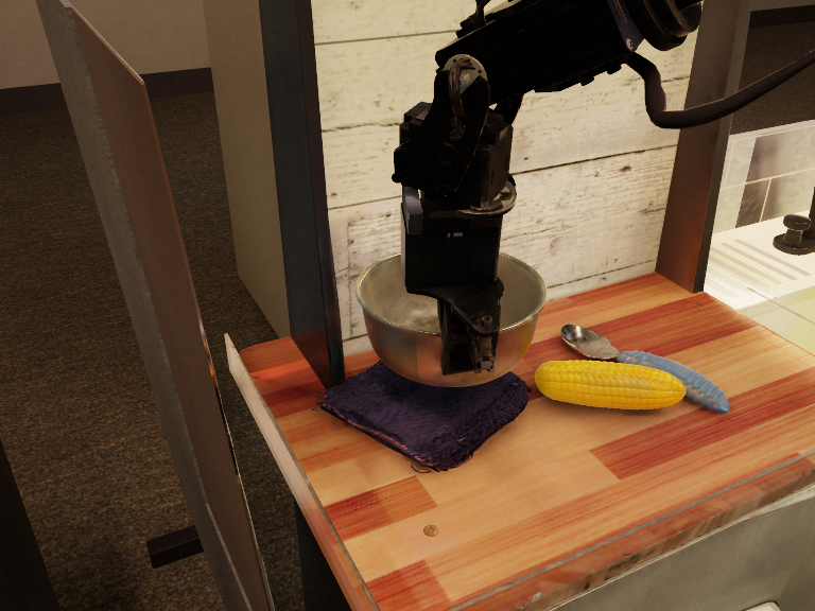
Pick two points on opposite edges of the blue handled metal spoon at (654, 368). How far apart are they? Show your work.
Actual span ≈ 12.9 cm
Edge pixels: (561, 328), (727, 400)
Apparent span = √((727 - 561)² + (400 - 328)²) = 181 px
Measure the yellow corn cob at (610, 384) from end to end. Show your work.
Actual span ≈ 9.6 cm
Edge pixels: (534, 379), (685, 390)
Apparent span = √((685 - 534)² + (390 - 379)²) = 151 px
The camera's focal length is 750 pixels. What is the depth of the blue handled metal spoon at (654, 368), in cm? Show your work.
Depth = focal length × actual span / apparent span = 750 × 12.9 / 181 = 53.5 cm
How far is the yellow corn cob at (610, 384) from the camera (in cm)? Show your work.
Depth = focal length × actual span / apparent span = 750 × 9.6 / 151 = 47.7 cm
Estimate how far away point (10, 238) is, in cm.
199.5
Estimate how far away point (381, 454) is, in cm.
46.7
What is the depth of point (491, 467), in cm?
45.6
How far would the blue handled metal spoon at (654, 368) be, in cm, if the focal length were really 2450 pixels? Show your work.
Depth = focal length × actual span / apparent span = 2450 × 12.9 / 181 = 174.6 cm
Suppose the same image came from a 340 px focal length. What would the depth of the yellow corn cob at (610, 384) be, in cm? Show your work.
Depth = focal length × actual span / apparent span = 340 × 9.6 / 151 = 21.6 cm
